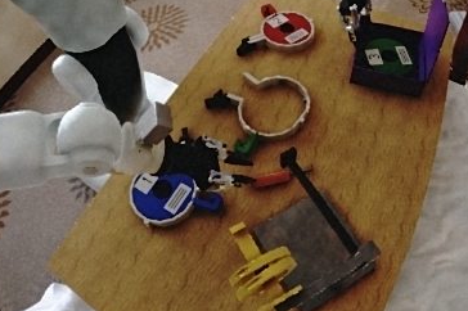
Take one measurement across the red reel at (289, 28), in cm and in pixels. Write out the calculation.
Real size ≈ 12.3 cm
Endpoints: (263, 28), (310, 28)
Apparent size = 310 − 263 = 47 px
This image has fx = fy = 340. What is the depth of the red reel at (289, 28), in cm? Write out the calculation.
Distance from the camera = focal length × real size / apparent size = 340 × 12.3 / 47 = 89.0 cm
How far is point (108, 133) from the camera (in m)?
0.428
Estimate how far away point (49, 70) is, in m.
2.089
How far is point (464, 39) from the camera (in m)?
0.772
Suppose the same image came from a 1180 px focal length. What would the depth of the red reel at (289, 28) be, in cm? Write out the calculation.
Distance from the camera = focal length × real size / apparent size = 1180 × 12.3 / 47 = 308.8 cm
